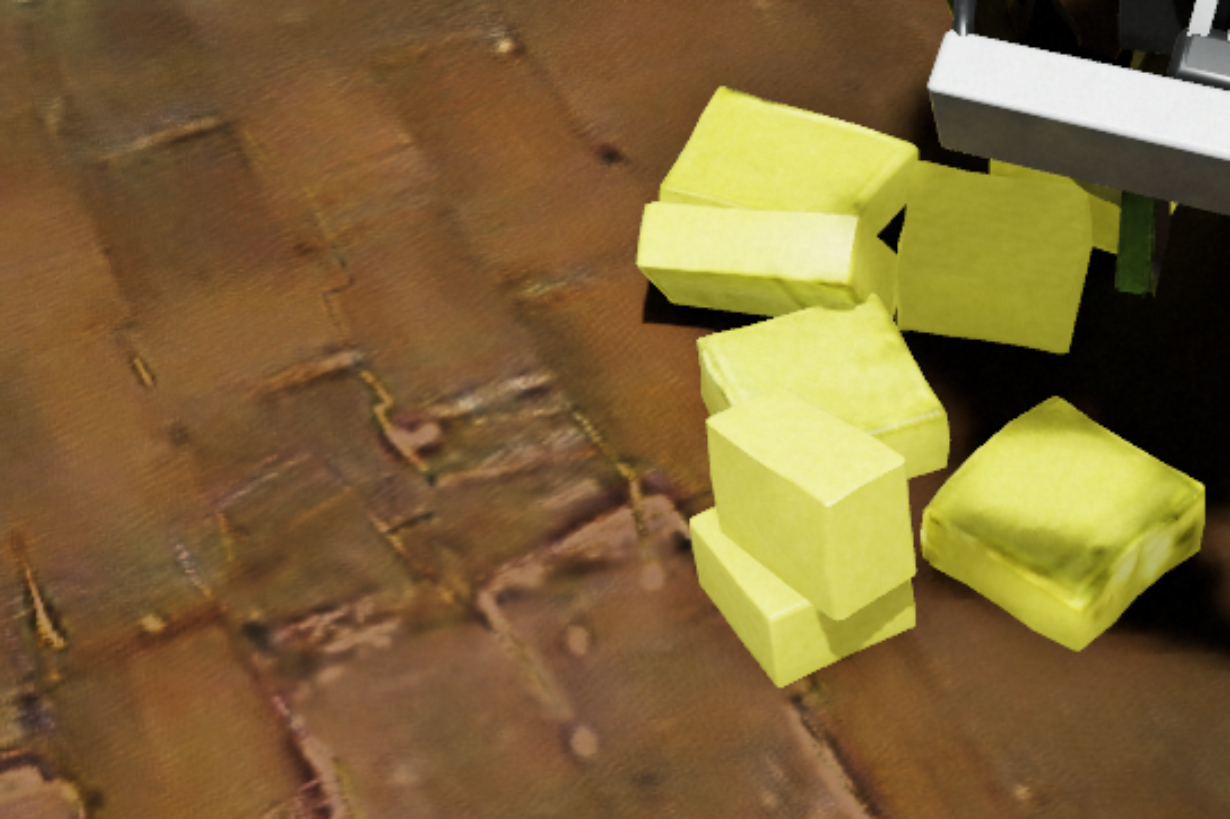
Prompt: width of the yellow block at 950,281?
A) 1.2 centimetres
B) 4.4 centimetres
C) 2.3 centimetres
D) 0.7 centimetres
Response: B

